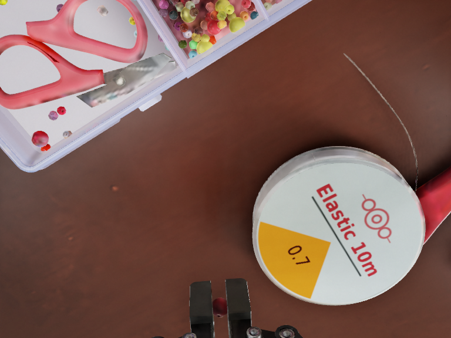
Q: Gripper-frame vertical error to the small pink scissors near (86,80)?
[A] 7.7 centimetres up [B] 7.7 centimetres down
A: [A]
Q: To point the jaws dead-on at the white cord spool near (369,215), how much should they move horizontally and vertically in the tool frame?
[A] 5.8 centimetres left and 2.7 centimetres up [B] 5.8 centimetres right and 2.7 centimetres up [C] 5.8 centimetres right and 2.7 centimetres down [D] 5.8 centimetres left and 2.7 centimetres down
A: [B]
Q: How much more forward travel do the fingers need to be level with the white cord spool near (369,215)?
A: 1.2 centimetres
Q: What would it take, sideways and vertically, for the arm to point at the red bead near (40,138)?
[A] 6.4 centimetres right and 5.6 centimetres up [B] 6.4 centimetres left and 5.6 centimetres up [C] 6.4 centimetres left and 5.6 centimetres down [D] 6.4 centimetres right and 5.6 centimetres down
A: [B]
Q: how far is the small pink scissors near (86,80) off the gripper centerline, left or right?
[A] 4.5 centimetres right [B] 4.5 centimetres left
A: [B]
